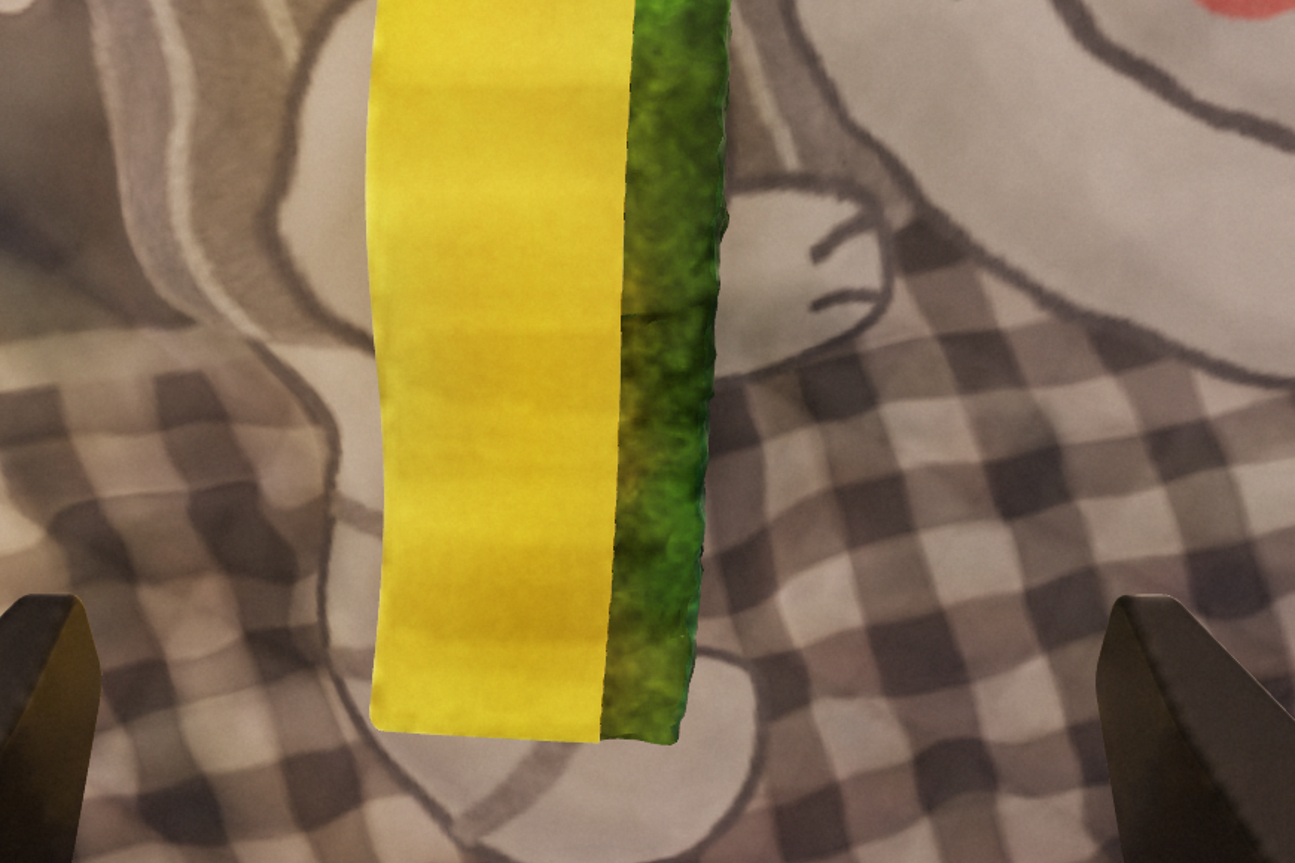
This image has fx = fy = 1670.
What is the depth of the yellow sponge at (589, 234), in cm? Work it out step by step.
Real size ≈ 2.9 cm
Edge pixels: (366, 228), (721, 238)
Apparent size = sqrt((721 - 366)^2 + (238 - 228)^2) = 355 px
Depth = focal length * real size / apparent size = 1670 * 2.9 / 355 = 13.6 cm
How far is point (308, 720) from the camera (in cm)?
22.9
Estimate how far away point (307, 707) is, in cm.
22.9
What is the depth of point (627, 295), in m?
0.14
